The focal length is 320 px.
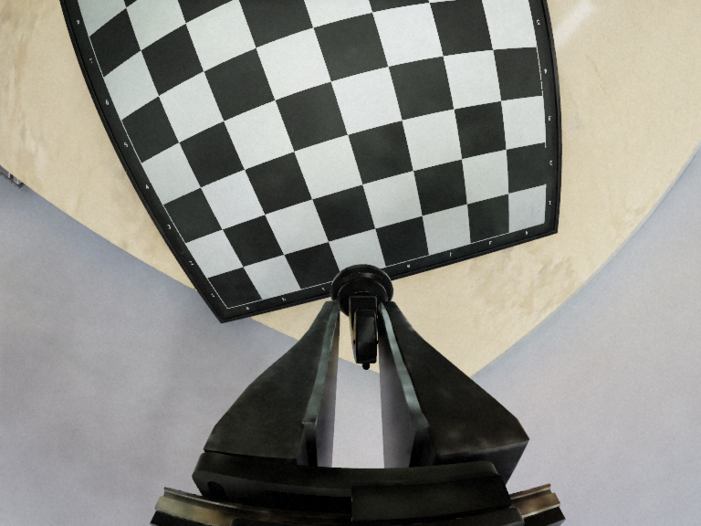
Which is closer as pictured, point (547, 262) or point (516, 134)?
point (516, 134)

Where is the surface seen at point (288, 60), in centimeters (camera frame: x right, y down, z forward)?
(-3.6, -11.8, 15.6)

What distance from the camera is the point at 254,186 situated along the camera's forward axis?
20.1cm

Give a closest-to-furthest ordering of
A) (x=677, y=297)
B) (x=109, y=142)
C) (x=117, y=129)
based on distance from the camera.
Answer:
1. (x=117, y=129)
2. (x=109, y=142)
3. (x=677, y=297)

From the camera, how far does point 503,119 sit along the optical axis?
0.18 meters

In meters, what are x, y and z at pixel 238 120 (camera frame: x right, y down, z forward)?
(-0.070, -0.088, 0.174)

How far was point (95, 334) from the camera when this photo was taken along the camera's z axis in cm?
20.6

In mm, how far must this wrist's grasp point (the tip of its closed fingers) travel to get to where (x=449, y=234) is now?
134

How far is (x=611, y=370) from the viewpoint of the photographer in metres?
0.26

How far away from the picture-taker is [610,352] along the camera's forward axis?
0.27 metres

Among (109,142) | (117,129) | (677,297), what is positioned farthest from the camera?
(677,297)

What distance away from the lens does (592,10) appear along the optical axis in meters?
0.14

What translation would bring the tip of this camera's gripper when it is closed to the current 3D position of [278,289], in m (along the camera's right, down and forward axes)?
(-0.063, -0.006, 0.123)

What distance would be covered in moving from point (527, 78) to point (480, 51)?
40mm

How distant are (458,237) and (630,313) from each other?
263 millimetres

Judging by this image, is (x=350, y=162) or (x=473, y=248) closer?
(x=350, y=162)

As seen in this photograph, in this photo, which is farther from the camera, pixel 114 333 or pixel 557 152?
pixel 114 333

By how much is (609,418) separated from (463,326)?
212 millimetres

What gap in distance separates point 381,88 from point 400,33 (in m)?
0.04

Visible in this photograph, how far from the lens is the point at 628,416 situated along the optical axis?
0.22m

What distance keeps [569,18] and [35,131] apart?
0.46 metres

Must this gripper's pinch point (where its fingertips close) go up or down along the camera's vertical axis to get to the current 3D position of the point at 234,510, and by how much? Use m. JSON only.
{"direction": "down", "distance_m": 0.020}

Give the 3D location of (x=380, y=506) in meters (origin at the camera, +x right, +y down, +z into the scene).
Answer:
(0.005, 0.041, 0.042)

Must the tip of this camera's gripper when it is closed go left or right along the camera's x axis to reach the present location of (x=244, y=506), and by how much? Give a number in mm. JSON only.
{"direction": "left", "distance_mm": 25}

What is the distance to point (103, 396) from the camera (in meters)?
0.18

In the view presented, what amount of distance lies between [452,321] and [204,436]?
0.27m

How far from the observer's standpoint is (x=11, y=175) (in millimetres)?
196
